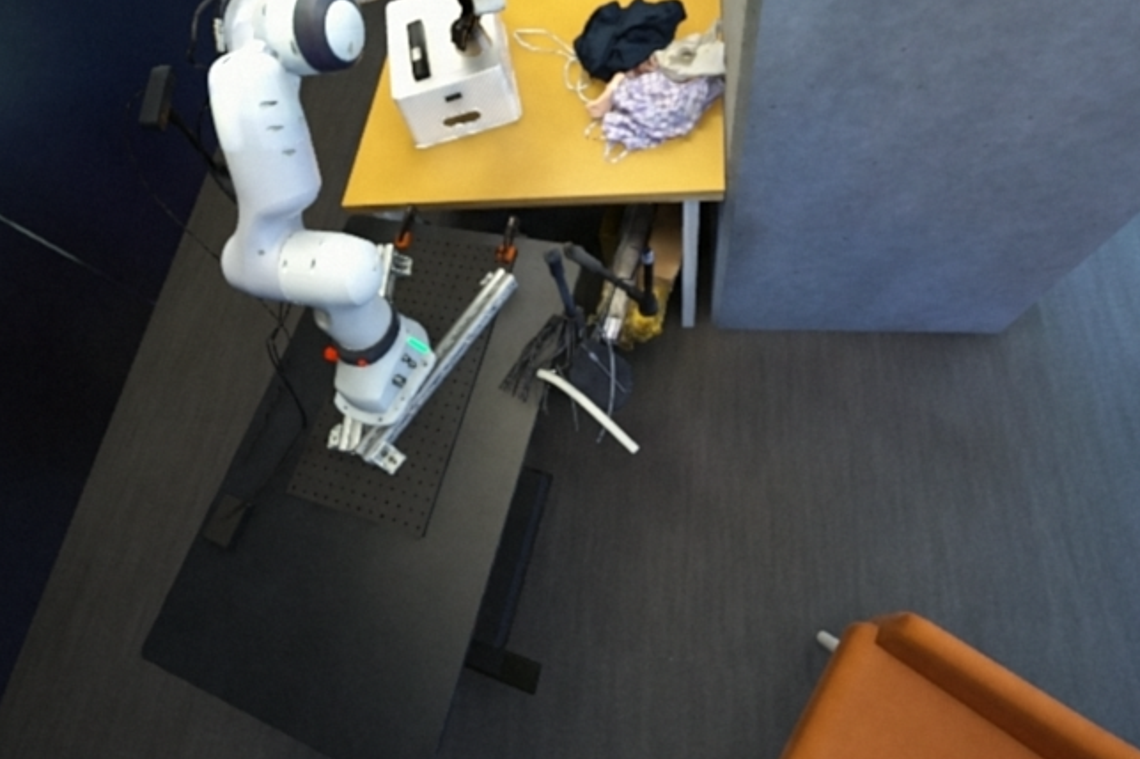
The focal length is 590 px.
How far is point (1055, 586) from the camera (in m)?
1.40
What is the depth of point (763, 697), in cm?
144.1
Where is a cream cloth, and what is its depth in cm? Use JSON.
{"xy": [694, 52], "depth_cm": 128.0}
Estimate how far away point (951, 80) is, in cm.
94.4
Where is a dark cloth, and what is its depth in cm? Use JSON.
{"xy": [598, 45], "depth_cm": 139.2}
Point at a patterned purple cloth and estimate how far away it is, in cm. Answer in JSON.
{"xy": [653, 100], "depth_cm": 130.8}
